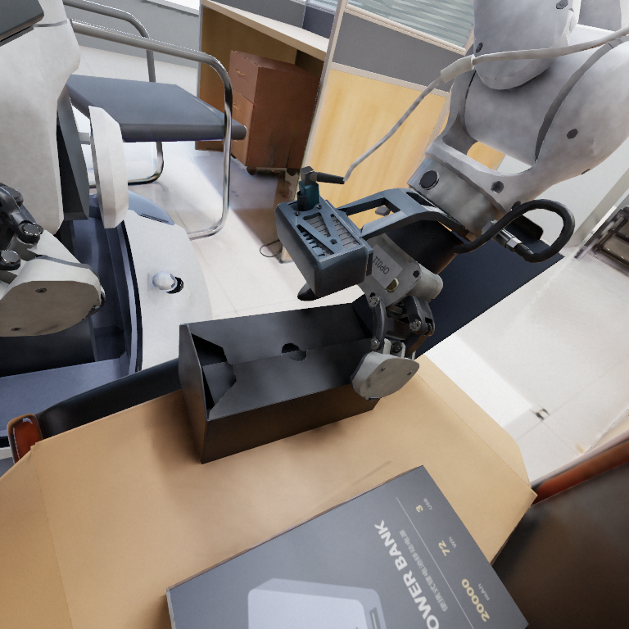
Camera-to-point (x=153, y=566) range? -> 23.1 centimetres
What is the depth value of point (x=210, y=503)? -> 26.7 centimetres
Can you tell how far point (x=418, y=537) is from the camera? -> 21.9 centimetres
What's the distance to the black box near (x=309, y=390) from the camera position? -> 28.3 centimetres
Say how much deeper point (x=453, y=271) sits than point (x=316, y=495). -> 5.7 centimetres
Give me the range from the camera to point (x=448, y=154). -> 23.0 centimetres
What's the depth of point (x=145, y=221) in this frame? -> 82.7 centimetres
